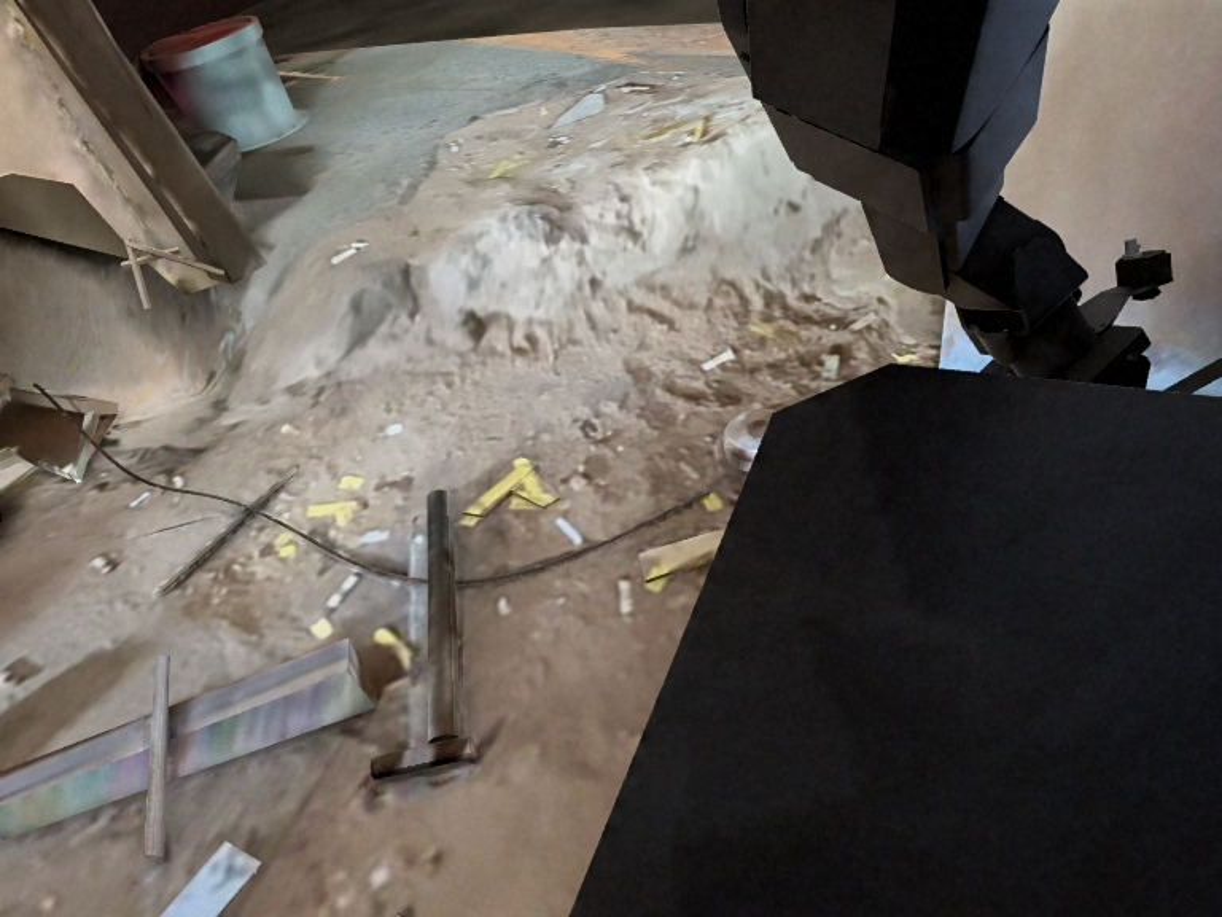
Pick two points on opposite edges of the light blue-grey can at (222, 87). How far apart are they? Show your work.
Actual span ≈ 17.2 cm
Endpoints: (178, 105), (274, 67)
Span in pixels = √((274 - 178)² + (105 - 67)²) = 103 px
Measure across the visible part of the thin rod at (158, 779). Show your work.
Actual span ≈ 15.3 cm
Endpoints: (153, 859), (166, 655)
Span in pixels = √((166 - 153)² + (859 - 655)²) = 204 px
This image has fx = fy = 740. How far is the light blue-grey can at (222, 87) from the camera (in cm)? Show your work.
Depth = focal length × actual span / span in pixels = 740 × 17.2 / 103 = 123.6 cm
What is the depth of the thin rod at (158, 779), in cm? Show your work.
Depth = focal length × actual span / span in pixels = 740 × 15.3 / 204 = 55.5 cm
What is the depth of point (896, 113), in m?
0.276
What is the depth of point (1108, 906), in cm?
26.1
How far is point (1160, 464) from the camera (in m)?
0.386
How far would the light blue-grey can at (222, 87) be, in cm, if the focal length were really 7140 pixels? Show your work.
Depth = focal length × actual span / span in pixels = 7140 × 17.2 / 103 = 1192.3 cm
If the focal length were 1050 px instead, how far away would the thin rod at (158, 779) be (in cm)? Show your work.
Depth = focal length × actual span / span in pixels = 1050 × 15.3 / 204 = 78.8 cm
